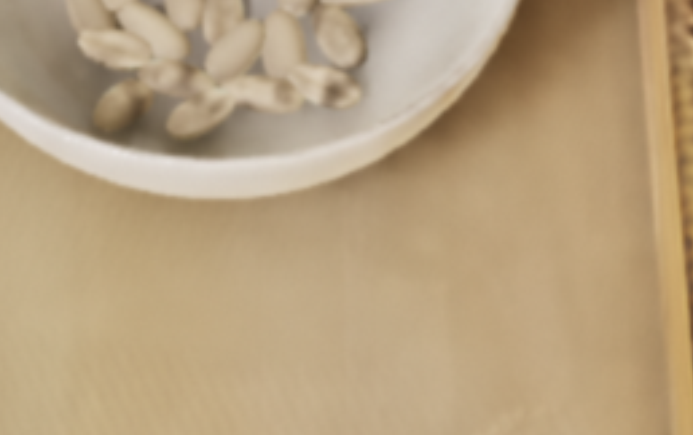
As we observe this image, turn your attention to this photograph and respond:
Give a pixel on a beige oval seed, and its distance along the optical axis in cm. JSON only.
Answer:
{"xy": [221, 12], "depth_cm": 118.5}

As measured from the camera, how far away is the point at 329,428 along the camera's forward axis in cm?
113.6

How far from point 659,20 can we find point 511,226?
60mm

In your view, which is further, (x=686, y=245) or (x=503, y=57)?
(x=503, y=57)

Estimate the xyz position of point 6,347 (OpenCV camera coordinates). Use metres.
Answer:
(-0.076, 0.029, 1.147)

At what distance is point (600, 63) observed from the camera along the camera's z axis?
1.192 meters

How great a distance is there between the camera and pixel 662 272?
114.7 centimetres

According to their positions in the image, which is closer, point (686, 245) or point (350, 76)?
point (686, 245)

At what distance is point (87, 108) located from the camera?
3.839 feet

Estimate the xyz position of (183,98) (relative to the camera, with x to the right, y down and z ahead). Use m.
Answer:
(-0.037, -0.027, 1.174)

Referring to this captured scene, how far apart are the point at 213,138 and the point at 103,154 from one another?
0.187ft

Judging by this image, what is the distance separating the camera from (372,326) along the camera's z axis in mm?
1151

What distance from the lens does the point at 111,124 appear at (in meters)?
1.164

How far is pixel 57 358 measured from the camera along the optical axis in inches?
45.11

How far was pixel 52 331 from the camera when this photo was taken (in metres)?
1.150

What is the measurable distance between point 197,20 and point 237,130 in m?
0.032
